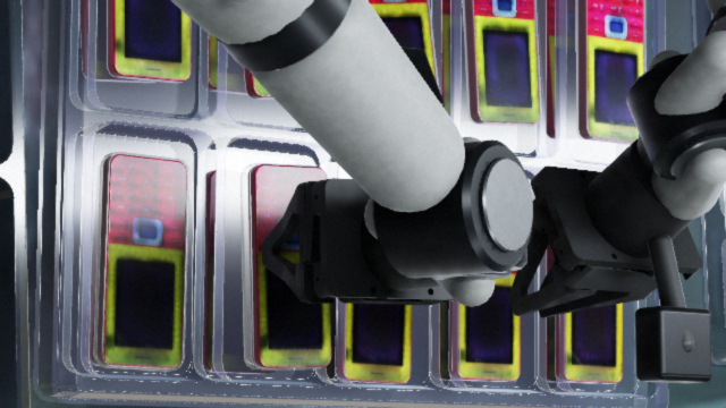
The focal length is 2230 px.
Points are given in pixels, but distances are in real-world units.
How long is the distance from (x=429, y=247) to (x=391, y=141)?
74 millimetres

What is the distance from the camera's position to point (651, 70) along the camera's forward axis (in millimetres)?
1220

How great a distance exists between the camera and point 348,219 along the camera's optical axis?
4.013 ft

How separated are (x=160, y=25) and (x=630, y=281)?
31.5 centimetres

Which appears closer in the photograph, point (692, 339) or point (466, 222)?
point (466, 222)

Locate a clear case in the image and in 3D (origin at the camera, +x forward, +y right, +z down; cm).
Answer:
(248, 336), at (132.5, -6.8, 7.9)

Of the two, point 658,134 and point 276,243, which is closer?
point 658,134

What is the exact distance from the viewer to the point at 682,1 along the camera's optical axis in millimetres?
1597

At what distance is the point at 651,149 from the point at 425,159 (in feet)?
0.744

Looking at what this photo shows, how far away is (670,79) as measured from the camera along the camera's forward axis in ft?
3.947

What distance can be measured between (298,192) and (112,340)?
0.138 meters

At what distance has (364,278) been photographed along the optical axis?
122.5cm

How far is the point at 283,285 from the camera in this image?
4.370 ft

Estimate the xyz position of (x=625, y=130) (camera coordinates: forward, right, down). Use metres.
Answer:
(1.509, 0.178, -0.050)

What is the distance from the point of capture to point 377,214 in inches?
42.33

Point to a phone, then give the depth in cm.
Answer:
(499, 99), 144.9 cm

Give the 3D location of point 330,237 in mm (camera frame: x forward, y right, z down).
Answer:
(1215, -18, 18)

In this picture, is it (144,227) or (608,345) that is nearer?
(144,227)

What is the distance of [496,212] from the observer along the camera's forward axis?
3.476 feet
